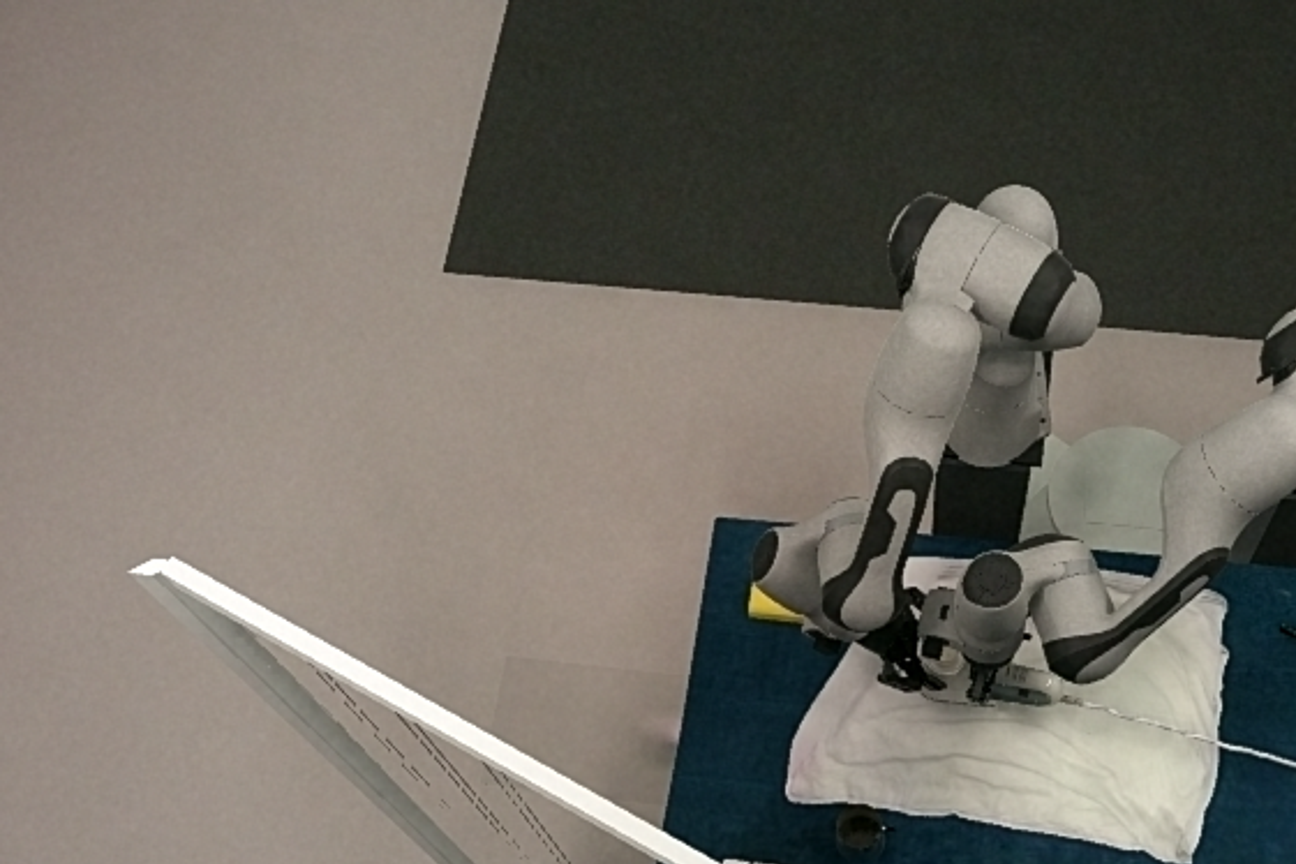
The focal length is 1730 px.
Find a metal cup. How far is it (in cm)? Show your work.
Pixel: (855, 818)
Edge pixels: (838, 814), (881, 852)
Span in pixels = sqrt((881 - 838)^2 + (852 - 814)^2) = 57 px
Actual span ≈ 7.5 cm
Distance from the camera = focal length * actual span / span in pixels = 1730 * 7.5 / 57 = 227.6 cm
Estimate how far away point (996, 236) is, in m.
1.909
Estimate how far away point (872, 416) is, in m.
1.978
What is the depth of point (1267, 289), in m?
3.446
